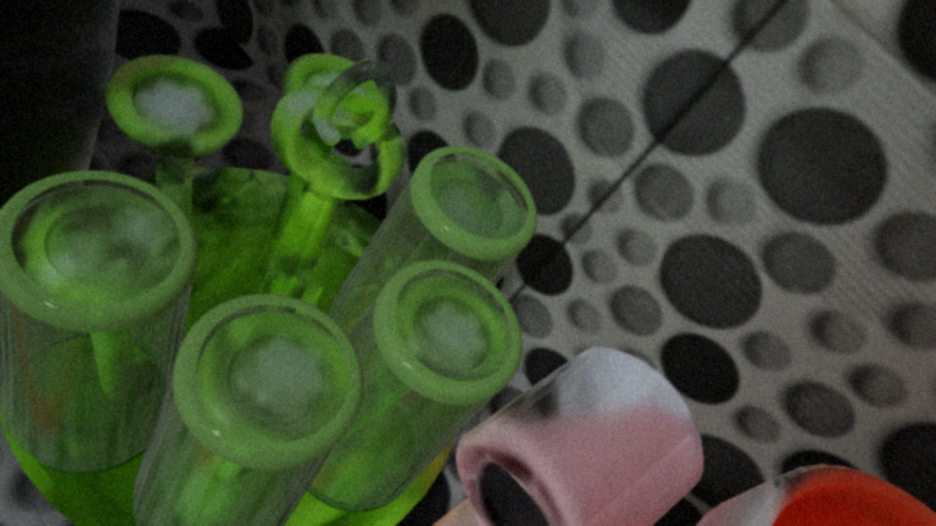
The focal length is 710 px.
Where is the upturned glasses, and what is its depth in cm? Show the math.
Location: (254, 395)
Endpoints: (164, 394), (332, 451)
Size in the image = sqrt((332 - 164)^2 + (451 - 394)^2) = 177 px
Physical size: about 4.9 cm
Distance from the camera = focal length * physical size / size in the image = 710 * 4.9 / 177 = 19.7 cm
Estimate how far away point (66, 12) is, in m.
0.214
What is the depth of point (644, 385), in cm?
20.7
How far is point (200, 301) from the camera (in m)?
0.335
